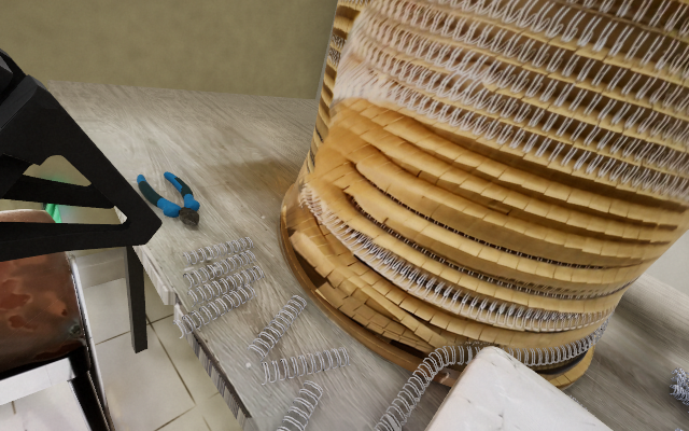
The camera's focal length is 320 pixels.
Q: For the spot at <674, 299> and the blue handled pliers at <191, 207>, whose distance to the camera is larger?
A: the spot at <674, 299>
Q: Which is the more distant of the long spiral wire at <393, 423> and the spot at <447, 361>?
A: the spot at <447, 361>
Q: Let me check the distance from the spot at <674, 299> to the long spiral wire at <393, 423>. Round it. Write numbers in words.
A: twenty-eight inches
Q: Check whether the spot at <654, 171> lies at a greater depth than the spot at <651, 428>. Reply YES or NO.
A: NO
Q: Which is closer to the camera if you compare the spot at <549, 223> and the spot at <303, 212>?
A: the spot at <549, 223>
Q: Estimate how far from the lens the spot at <601, 408> is. Round it. Write numbers in words.
A: fourteen inches
Q: The blue handled pliers at <191, 207> from the spot at <601, 408>, distance? Round it. Write numbers in words.
A: twenty-one inches
